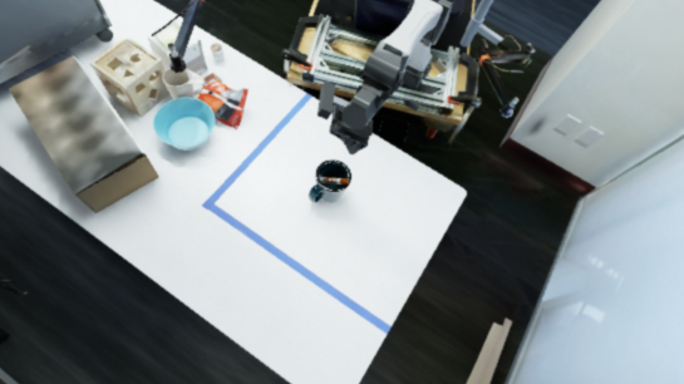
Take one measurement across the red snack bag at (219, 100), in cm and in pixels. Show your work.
True size ~ 14.1 cm
Endpoints: (199, 93), (243, 109)
Size in pixels = sqrt((243 - 199)**2 + (109 - 93)**2) = 47 px
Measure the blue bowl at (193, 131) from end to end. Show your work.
True size ~ 16.2 cm
Endpoints: (173, 145), (194, 98)
Size in pixels = sqrt((194 - 173)**2 + (145 - 98)**2) = 51 px
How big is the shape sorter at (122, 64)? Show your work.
True size ~ 11.5 cm
Endpoints: (111, 74), (141, 50)
Size in pixels = sqrt((141 - 111)**2 + (74 - 50)**2) = 38 px
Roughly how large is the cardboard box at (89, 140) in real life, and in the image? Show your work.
True size ~ 42.5 cm
Endpoints: (44, 70), (124, 196)
Size in pixels = sqrt((124 - 44)**2 + (196 - 70)**2) = 149 px
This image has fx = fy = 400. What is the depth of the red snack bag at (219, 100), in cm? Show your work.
Depth = focal length * true size / size in pixels = 400 * 14.1 / 47 = 120.0 cm
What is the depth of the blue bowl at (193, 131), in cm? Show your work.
Depth = focal length * true size / size in pixels = 400 * 16.2 / 51 = 127.1 cm
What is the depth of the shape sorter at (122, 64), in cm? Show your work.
Depth = focal length * true size / size in pixels = 400 * 11.5 / 38 = 121.1 cm
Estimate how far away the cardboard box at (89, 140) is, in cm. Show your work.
Depth = focal length * true size / size in pixels = 400 * 42.5 / 149 = 114.1 cm
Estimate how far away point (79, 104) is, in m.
1.10
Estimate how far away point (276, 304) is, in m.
1.07
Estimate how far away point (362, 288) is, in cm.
111.0
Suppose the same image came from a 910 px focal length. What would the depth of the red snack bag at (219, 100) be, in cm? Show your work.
Depth = focal length * true size / size in pixels = 910 * 14.1 / 47 = 273.0 cm
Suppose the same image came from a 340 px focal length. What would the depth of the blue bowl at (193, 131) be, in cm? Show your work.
Depth = focal length * true size / size in pixels = 340 * 16.2 / 51 = 108.0 cm
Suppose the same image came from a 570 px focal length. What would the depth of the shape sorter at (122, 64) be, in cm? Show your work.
Depth = focal length * true size / size in pixels = 570 * 11.5 / 38 = 172.5 cm
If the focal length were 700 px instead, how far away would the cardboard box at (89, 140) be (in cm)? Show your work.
Depth = focal length * true size / size in pixels = 700 * 42.5 / 149 = 199.7 cm
